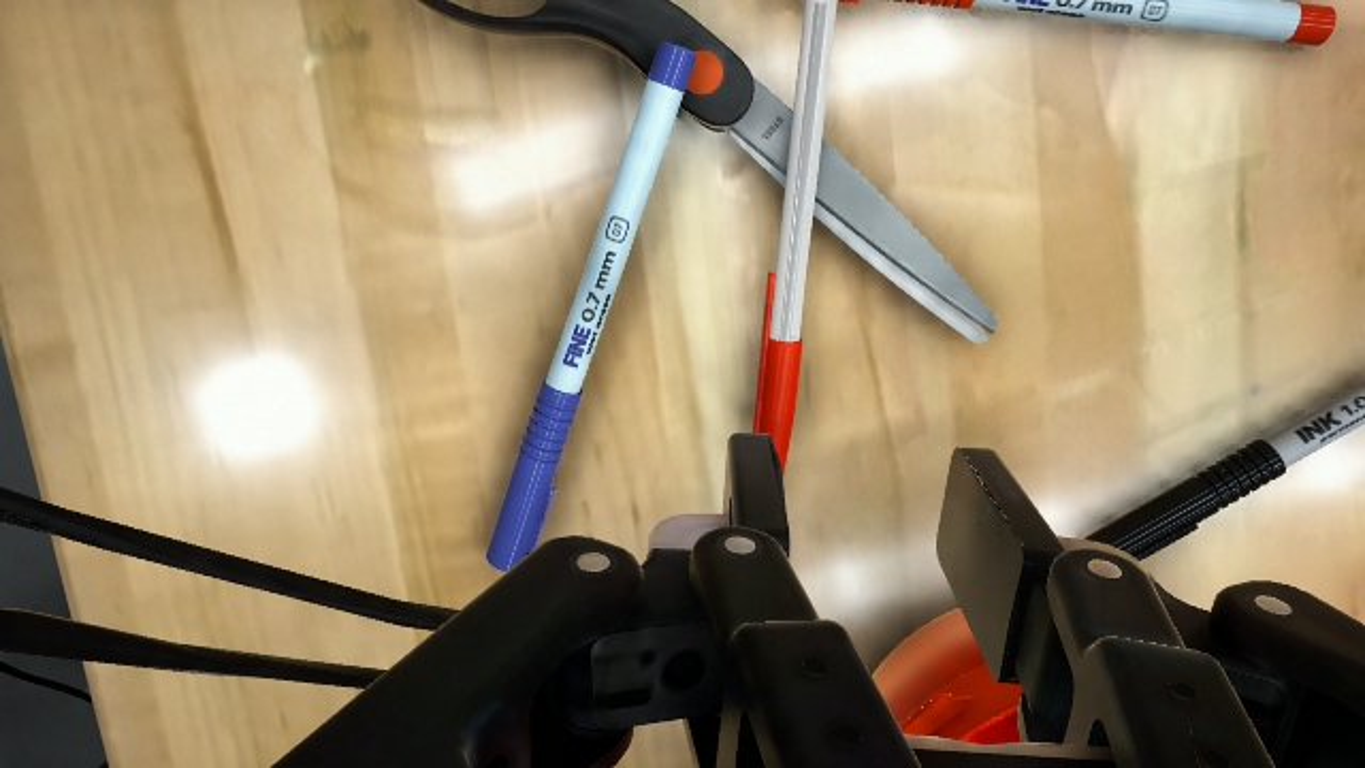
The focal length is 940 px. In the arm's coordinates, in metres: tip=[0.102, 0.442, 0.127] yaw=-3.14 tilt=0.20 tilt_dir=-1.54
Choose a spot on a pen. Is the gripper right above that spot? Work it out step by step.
Pen: pixel (813, 97)
Where the gripper would land: (797, 391)
Gap right in the picture ≈ -0.005 m
Gap up in the picture ≈ 0.074 m
Picture right, in the arm's axes = (cos(yaw), sin(yaw)) = (cos(-3.14), sin(-3.14)) = (-1.000, -0.002)
Picture up, in the arm's axes = (-sin(yaw), cos(yaw)) = (0.002, -1.000)
Move = gap right × picture right + gap up × picture up = -0.005 × (-1.000, -0.002) + 0.074 × (0.002, -1.000) = (0.005, -0.074) m
Goal = tip + move = (0.102, 0.442) + (0.005, -0.074) = (0.107, 0.368) m
Distance to move = √(0.005² + (-0.074)²) = 0.074 m
Lined up (within 0.02 m)? 0.074 ≥ 0.02, so no
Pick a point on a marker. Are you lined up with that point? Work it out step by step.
Marker: pixel (615, 225)
Where the gripper would land: (797, 391)
Gap right in the picture ≈ -0.050 m
Gap up in the picture ≈ 0.040 m
Picture right, in the arm's axes = (cos(yaw), sin(yaw)) = (cos(-3.14), sin(-3.14)) = (-1.000, -0.002)
Picture up, in the arm's axes = (-sin(yaw), cos(yaw)) = (0.002, -1.000)
Move = gap right × picture right + gap up × picture up = -0.050 × (-1.000, -0.002) + 0.040 × (0.002, -1.000) = (0.050, -0.040) m
Goal = tip + move = (0.102, 0.442) + (0.050, -0.040) = (0.152, 0.402) m
Distance to move = √(0.050² + (-0.040)²) = 0.064 m
Lined up (within 0.02 m)? 0.064 ≥ 0.02, so no
